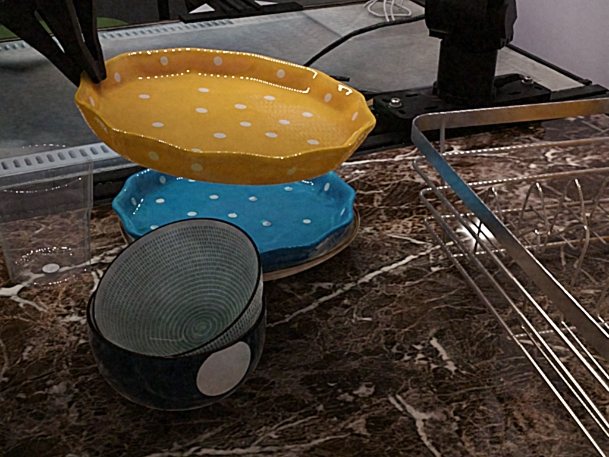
In terms of distance to the camera, between the yellow plate at <219, 125> and the white cable at <402, 7> the larger belongs to the white cable.
The metal wire dish rack at <471, 199> appears at a camera distance of 61 centimeters.
Seen from the camera, the dark blue bowl at <163, 388> lies at a depth of 54 centimeters.
The clear drinking glass at <35, 243> appears at a camera distance of 67 centimeters.
A string stretched from the spot at pixel <301, 61> to the white cable at <402, 7> would measure 28 centimeters.
The depth of the spot at pixel <67, 135> exceeds that of the spot at pixel <151, 340> by 36 centimeters.
